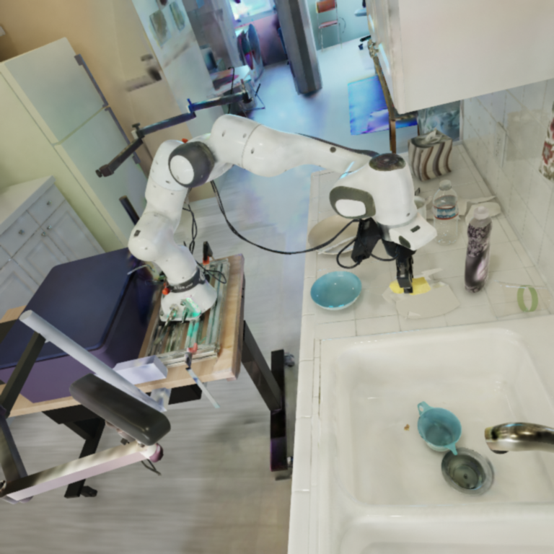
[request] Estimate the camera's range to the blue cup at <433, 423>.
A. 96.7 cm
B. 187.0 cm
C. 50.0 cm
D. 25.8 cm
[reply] A.
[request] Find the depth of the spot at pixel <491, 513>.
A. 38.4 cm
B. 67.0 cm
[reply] B.
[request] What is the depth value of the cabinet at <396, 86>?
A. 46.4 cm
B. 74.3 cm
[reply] B.
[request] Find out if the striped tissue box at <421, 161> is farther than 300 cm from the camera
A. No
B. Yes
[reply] A.
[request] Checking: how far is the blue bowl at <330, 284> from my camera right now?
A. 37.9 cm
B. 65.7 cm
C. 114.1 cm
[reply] C.
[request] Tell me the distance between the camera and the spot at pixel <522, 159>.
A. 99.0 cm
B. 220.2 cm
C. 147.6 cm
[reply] A.
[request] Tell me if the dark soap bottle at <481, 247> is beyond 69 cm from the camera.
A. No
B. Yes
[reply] B.
